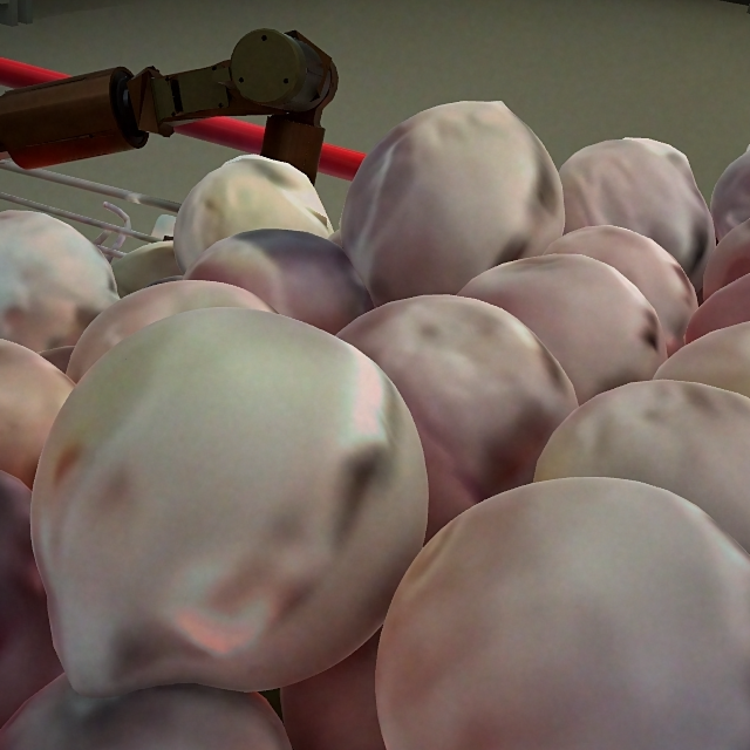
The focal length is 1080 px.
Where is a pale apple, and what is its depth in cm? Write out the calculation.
Position in the image: (277, 543)
Opposite edges: (30, 508), (428, 491)
Span in pixels = √((428 - 30)² + (508 - 491)²) = 398 px
Actual span ≈ 9.6 cm
Distance = focal length · actual span / span in pixels = 1080 · 9.6 / 398 = 26.1 cm
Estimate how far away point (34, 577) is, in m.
0.281
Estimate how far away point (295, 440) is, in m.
0.242
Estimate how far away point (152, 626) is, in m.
0.245
